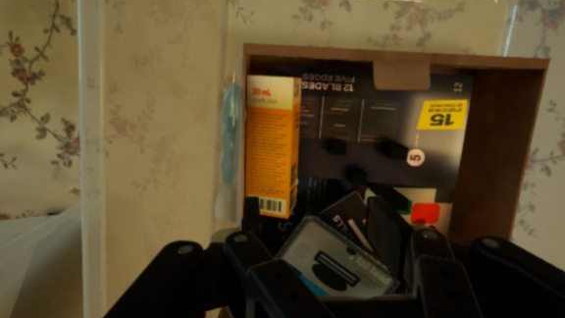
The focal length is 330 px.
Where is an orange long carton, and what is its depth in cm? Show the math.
Position in the image: (274, 159)
Opposite edges: (268, 215), (274, 76)
Apparent span = sqrt((274 - 268)^2 + (215 - 76)^2) = 139 px
Real span: about 13.2 cm
Distance = focal length * real span / apparent span = 330 * 13.2 / 139 = 31.3 cm
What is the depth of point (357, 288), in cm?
32.3
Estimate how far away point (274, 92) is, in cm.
29.5
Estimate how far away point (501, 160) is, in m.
0.347
